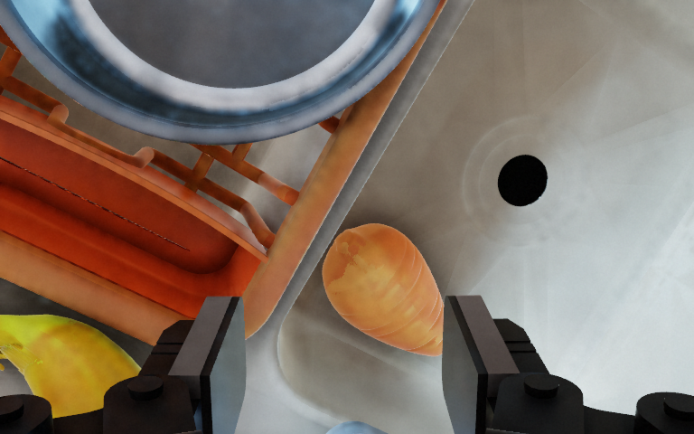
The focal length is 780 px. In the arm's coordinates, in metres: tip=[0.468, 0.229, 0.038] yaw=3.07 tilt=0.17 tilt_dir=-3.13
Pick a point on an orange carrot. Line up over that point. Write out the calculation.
Orange carrot: at (390, 293)
Going straight down, the gripper lands at: (311, 272)
Offset right in the picture ≈ 0.028 m
Offset up in the picture ≈ -0.019 m
Picture right, in the arm's axes = (cos(yaw), sin(yaw)) = (cos(3.07), sin(3.07)) = (-0.997, 0.072)
Picture up, in the arm's axes = (-sin(yaw), cos(yaw)) = (-0.072, -0.997)
Move = offset right · picture right + offset up · picture up = 0.028 · (-0.997, 0.072) + (-0.019) · (-0.072, -0.997) = (-0.027, 0.021) m
New position = tip + move = (0.468, 0.229) + (-0.027, 0.021) = (0.441, 0.250) m
Distance to move = √((-0.027)² + 0.021²) = 0.034 m
Lined up already (within 0.02 m)? 0.034 ≥ 0.02, so no
